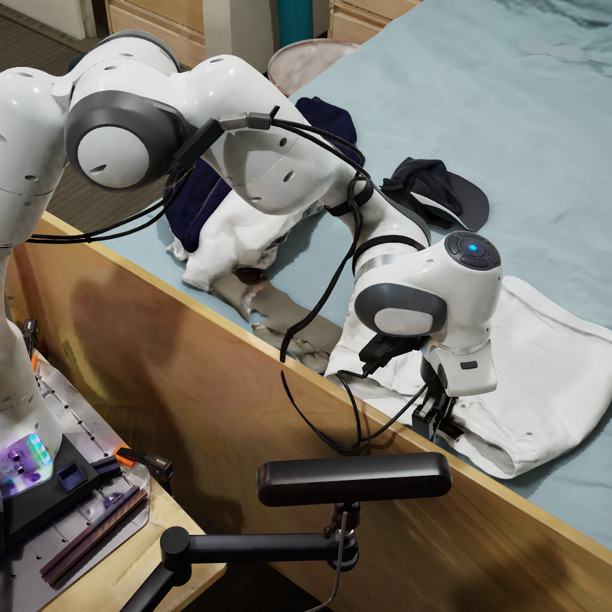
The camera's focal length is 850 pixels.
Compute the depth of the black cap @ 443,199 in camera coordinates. Roughly 5.5 feet
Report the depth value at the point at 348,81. Roughly 6.6 feet
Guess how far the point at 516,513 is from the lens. Roughly 3.4 feet
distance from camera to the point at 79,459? Roughly 4.1 feet
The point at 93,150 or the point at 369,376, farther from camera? The point at 369,376
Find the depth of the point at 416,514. Roughly 3.9 feet
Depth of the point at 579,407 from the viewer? Roughly 4.3 feet
